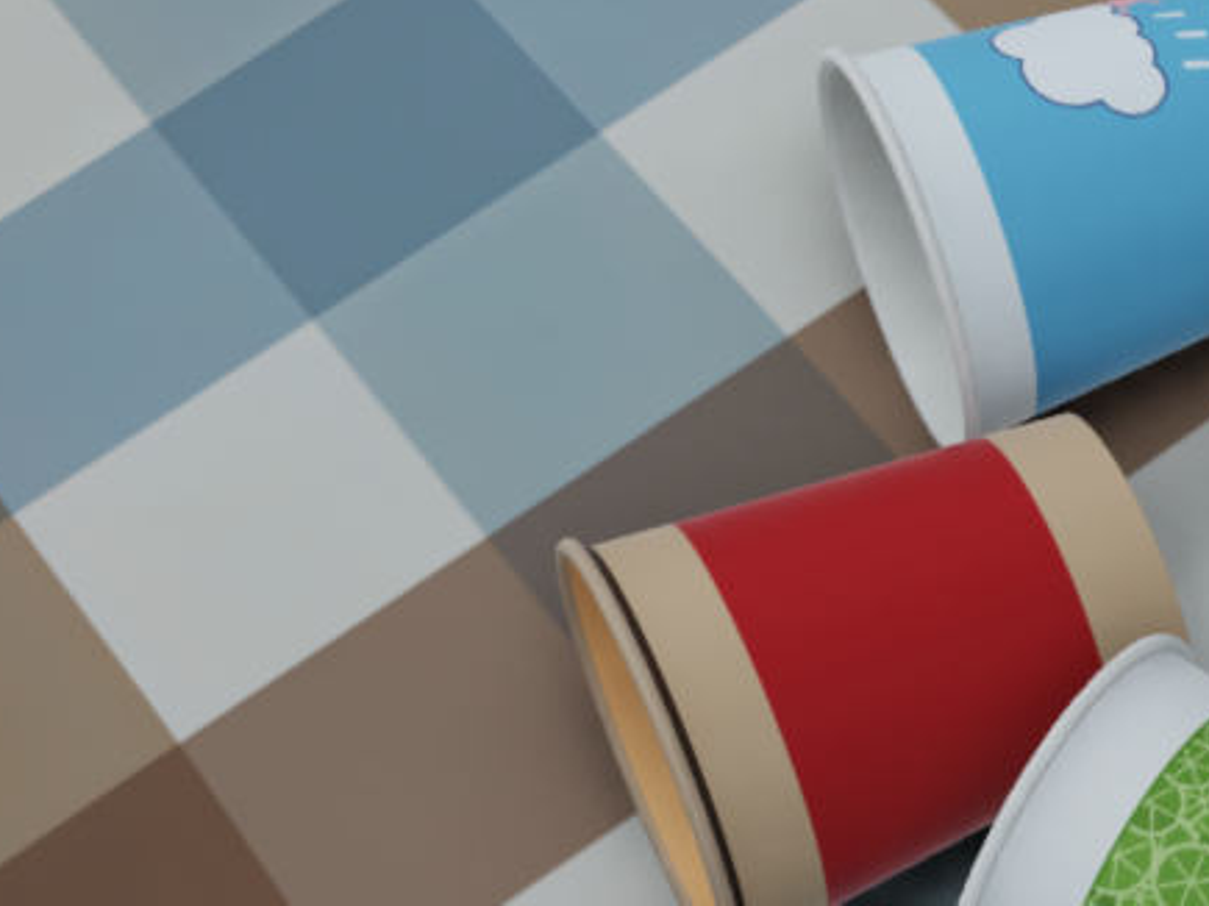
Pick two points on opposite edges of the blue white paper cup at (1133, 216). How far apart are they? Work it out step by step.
Physical size ≈ 5.8 cm
Opposite edges: (1074, 8), (1172, 352)
Size in pixels = √((1172 − 1074)² + (352 − 8)²) = 358 px
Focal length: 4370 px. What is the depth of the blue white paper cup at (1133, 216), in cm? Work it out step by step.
Distance from the camera = focal length × physical size / size in pixels = 4370 × 5.8 / 358 = 70.8 cm
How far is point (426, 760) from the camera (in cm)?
72.1
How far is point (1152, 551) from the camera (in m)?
0.66
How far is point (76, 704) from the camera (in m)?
0.74
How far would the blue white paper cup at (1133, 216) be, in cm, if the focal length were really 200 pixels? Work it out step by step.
Distance from the camera = focal length × physical size / size in pixels = 200 × 5.8 / 358 = 3.2 cm
